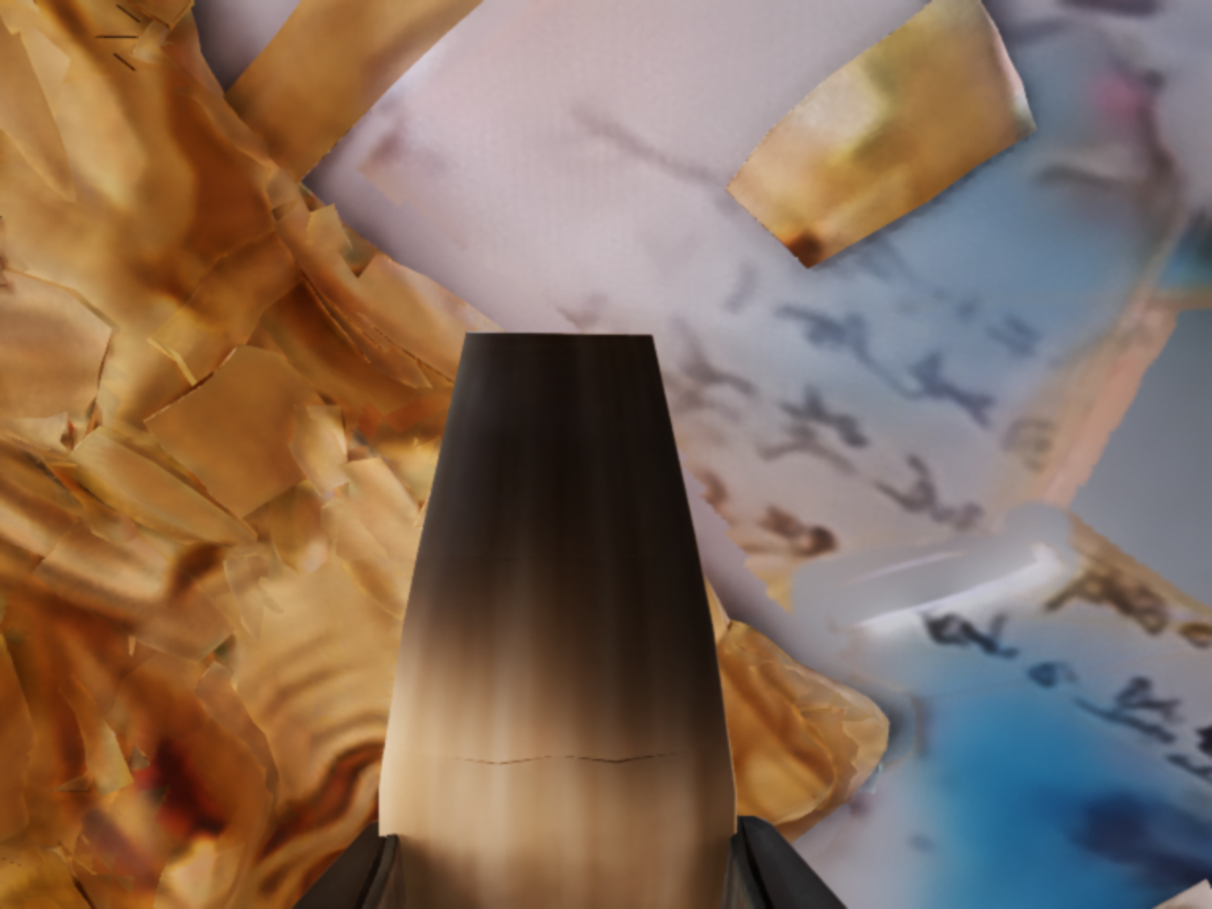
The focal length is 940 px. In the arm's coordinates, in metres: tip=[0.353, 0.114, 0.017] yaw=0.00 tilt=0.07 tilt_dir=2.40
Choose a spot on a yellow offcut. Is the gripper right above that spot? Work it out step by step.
Yellow offcut: at (942, 90)
Going straight down, the gripper lands at: (588, 503)
Gap right in the picture ≈ 0.061 m
Gap up in the picture ≈ 0.077 m
Picture right, in the arm's axes = (cos(yaw), sin(yaw)) = (cos(0.00), sin(0.00)) = (1.000, 0.000)
Picture up, in the arm's axes = (-sin(yaw), cos(yaw)) = (0.000, 1.000)
Move = gap right · picture right + gap up · picture up = 0.061 · (1.000, 0.000) + 0.077 · (0.000, 1.000) = (0.061, 0.077) m
Goal = tip + move = (0.353, 0.114) + (0.061, 0.077) = (0.414, 0.191) m
Length of the move = √(0.061² + 0.077²) = 0.098 m
Lined up (within 0.02 m)? 0.098 ≥ 0.02, so no
